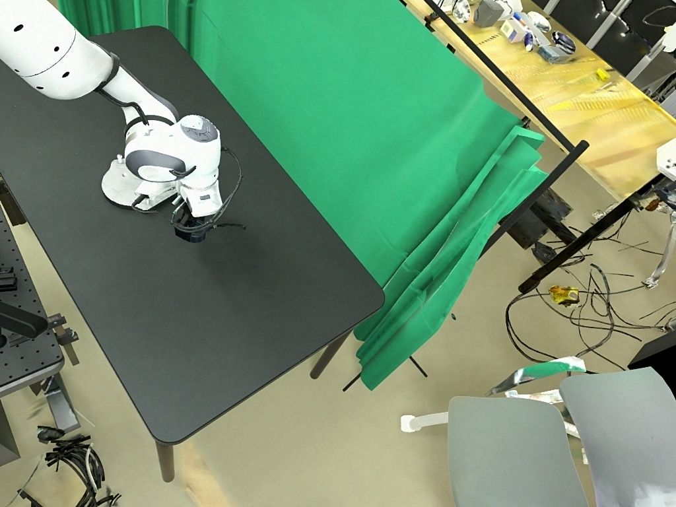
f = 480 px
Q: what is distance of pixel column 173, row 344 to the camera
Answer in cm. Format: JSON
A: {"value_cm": 113}
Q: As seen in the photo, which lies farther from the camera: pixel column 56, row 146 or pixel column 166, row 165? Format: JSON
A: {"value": "pixel column 56, row 146"}
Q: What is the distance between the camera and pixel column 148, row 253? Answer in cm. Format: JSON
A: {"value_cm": 123}
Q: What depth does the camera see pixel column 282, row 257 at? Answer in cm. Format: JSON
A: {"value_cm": 133}
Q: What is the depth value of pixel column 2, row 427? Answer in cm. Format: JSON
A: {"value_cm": 146}
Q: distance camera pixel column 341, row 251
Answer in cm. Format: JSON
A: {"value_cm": 140}
